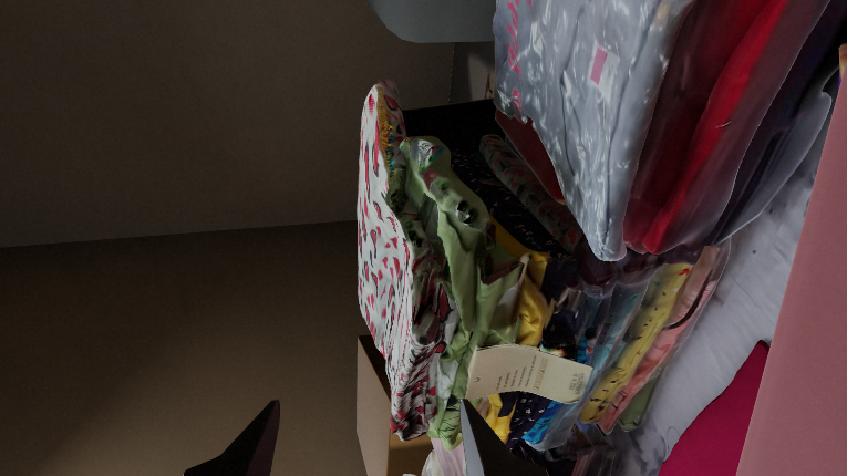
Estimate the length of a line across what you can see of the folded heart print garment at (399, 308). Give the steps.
Actual size ≈ 36.0 cm
Edges: (382, 79), (409, 440)
Size in pixels = √((409 - 382)² + (440 - 79)²) = 362 px
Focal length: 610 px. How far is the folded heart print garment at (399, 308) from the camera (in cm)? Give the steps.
Depth = focal length × actual size / size in pixels = 610 × 36.0 / 362 = 60.7 cm
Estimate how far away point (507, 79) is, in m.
0.531
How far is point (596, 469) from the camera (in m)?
0.689
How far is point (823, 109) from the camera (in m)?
0.372
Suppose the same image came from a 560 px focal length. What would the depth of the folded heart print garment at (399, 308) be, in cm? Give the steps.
Depth = focal length × actual size / size in pixels = 560 × 36.0 / 362 = 55.7 cm
